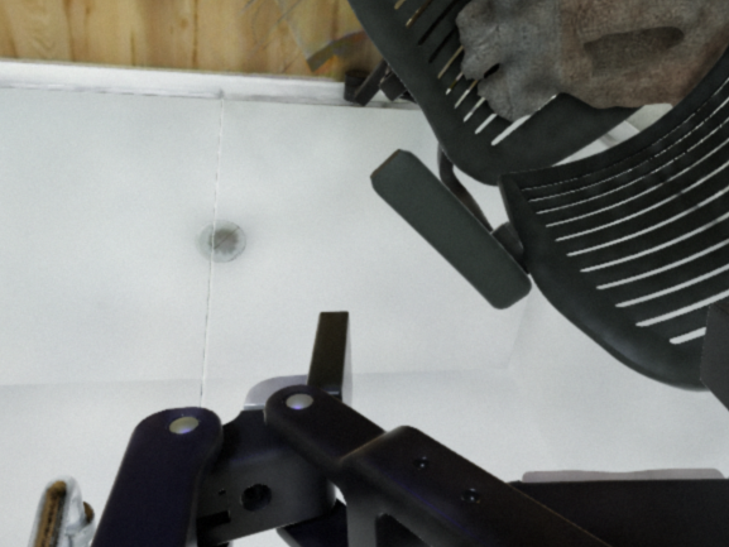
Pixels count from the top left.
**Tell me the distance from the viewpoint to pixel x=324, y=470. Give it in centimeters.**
10

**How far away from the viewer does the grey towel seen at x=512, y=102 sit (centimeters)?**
81

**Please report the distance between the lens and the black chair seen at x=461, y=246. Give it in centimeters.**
65

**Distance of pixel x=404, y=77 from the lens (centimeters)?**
76

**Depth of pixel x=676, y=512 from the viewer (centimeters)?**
9

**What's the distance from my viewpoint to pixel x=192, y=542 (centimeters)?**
9

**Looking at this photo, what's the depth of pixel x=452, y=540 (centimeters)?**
8

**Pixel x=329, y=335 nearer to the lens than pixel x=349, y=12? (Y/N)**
Y

